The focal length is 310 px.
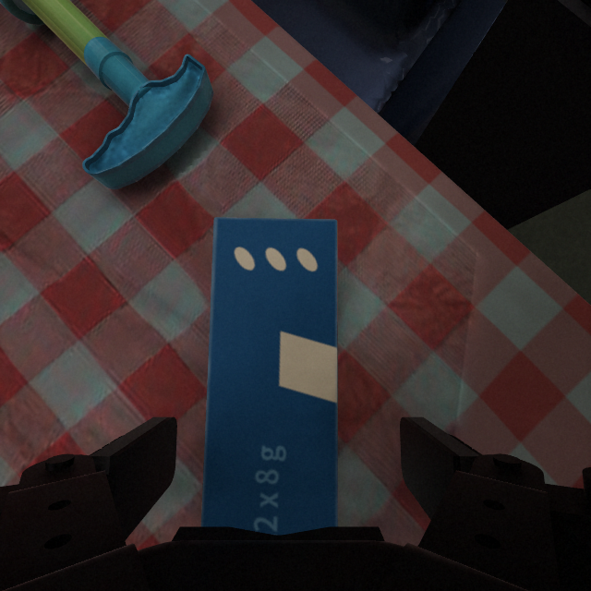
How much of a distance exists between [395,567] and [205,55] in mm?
225

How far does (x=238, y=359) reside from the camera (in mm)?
95

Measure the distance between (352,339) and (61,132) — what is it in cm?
19.2

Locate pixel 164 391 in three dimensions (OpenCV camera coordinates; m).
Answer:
(-0.064, 0.047, 0.152)

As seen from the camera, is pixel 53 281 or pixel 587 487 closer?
pixel 587 487

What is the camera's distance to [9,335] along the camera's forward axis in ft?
0.508

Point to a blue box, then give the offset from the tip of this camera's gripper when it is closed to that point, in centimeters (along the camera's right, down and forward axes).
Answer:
(288, 312), offset (0.0, -4.8, -1.5)

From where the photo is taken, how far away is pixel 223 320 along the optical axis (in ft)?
0.316

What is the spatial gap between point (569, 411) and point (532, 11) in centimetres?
24.1

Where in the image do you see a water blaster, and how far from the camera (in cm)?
[147, 149], 14.5 cm

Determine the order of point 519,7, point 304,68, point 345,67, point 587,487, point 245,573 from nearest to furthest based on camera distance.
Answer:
point 245,573 → point 587,487 → point 304,68 → point 519,7 → point 345,67

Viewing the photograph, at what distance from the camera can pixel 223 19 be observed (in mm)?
178

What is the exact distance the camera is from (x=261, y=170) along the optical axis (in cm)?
16.7

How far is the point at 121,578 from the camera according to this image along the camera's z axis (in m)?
0.026

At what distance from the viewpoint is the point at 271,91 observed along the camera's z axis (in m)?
0.173

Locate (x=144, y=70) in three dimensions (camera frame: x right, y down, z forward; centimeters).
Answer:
(-8.5, -12.6, 17.4)

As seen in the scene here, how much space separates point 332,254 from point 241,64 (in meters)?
0.146

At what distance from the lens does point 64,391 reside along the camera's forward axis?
152mm
